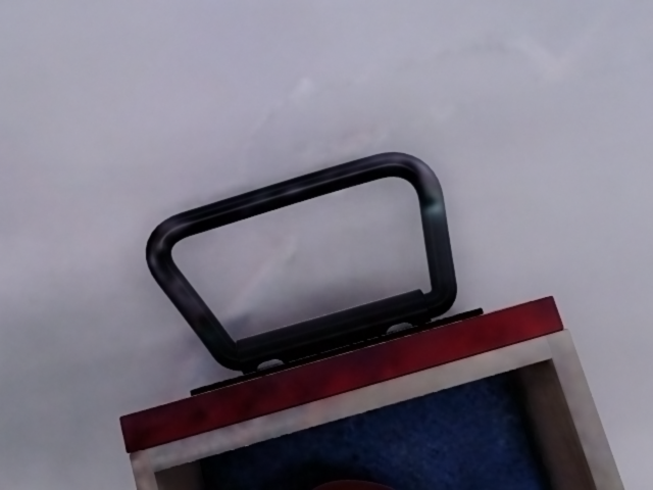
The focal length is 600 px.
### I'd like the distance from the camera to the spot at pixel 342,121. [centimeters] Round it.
Close to 25 cm.

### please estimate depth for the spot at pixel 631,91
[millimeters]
Estimated at 253 mm.

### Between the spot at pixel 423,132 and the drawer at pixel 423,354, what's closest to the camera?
Closer: the drawer at pixel 423,354

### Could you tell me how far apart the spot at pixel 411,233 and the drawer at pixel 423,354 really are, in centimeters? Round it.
Roughly 10 cm.

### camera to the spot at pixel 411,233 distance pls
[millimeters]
Close to 244 mm.

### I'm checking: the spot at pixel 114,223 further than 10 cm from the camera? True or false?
true

